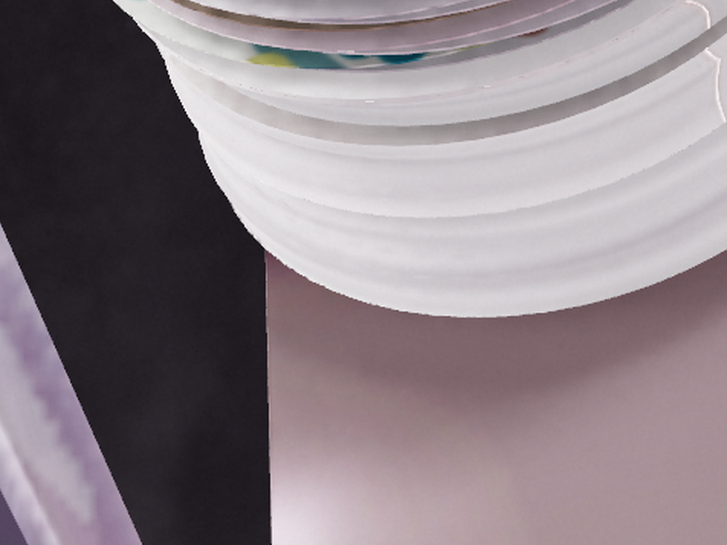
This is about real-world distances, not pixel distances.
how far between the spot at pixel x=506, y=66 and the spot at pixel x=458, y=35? Around 1.2 centimetres
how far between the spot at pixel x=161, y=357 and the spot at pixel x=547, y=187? Around 40.4 centimetres
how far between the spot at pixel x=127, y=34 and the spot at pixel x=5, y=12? Around 3.6 centimetres
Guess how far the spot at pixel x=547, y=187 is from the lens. Around 52.8 centimetres
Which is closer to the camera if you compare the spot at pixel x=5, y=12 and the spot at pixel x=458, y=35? The spot at pixel x=458, y=35
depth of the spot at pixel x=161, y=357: Around 91.8 centimetres
